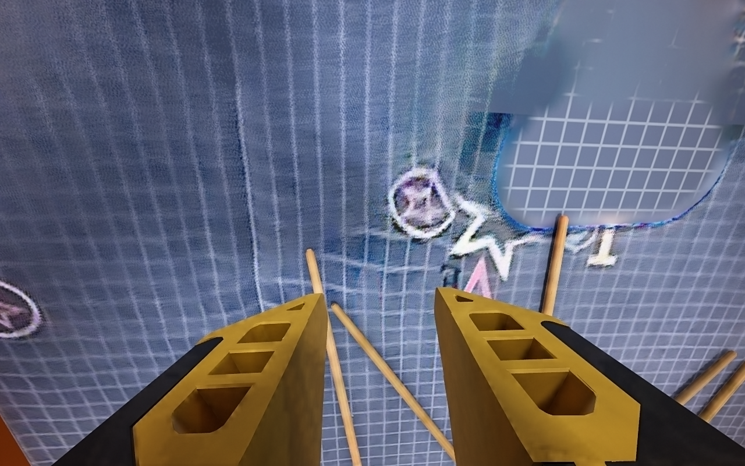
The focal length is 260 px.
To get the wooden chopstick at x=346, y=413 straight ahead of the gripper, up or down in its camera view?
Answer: down
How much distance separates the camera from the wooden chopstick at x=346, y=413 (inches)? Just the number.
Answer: 7.9
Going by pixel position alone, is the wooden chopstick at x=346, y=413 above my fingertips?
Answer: no
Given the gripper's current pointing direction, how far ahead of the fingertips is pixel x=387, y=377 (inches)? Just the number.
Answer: 1.5
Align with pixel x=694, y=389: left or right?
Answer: right
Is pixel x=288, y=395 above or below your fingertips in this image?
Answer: below
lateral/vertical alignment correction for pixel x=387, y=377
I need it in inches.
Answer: right 0.3, down 4.7
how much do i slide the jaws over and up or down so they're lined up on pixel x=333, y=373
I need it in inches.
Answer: left 1.2, down 4.4
